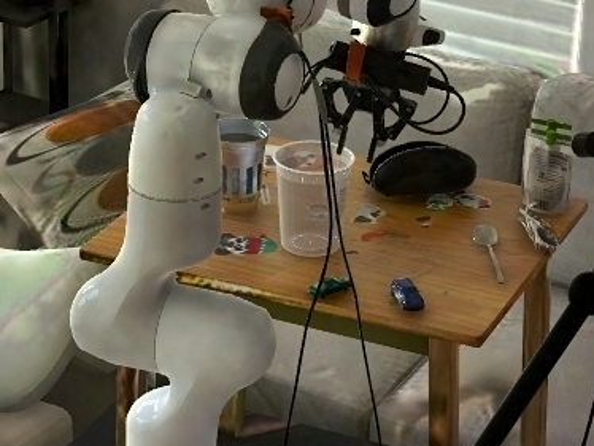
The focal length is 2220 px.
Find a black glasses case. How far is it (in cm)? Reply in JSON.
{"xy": [408, 164], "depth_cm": 332.7}
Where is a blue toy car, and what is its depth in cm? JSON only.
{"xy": [402, 289], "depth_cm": 304.0}
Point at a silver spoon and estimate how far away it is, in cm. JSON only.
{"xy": [485, 234], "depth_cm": 324.8}
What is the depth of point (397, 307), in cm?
304.1
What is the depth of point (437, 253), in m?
3.20
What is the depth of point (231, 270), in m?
3.12
